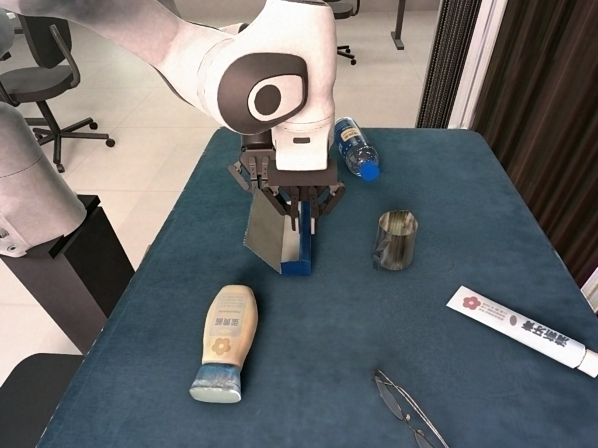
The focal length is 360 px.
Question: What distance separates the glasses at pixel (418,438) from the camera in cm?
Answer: About 37.6 cm

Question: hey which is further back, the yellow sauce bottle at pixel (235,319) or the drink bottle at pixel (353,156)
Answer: The drink bottle

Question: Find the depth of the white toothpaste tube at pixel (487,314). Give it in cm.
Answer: About 51.1 cm

